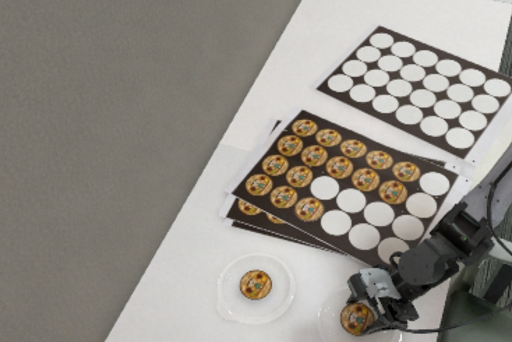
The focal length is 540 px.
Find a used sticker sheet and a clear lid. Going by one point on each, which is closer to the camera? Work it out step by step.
Used sticker sheet: pixel (441, 117), depth ~ 128.6 cm
Clear lid: pixel (230, 279), depth ~ 106.0 cm
Compare the depths: 106.0 < 128.6
Closer: clear lid
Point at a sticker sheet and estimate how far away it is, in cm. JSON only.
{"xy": [381, 180], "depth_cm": 118.0}
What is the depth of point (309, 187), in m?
1.182
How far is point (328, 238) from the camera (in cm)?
110.4
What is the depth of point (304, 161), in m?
1.227
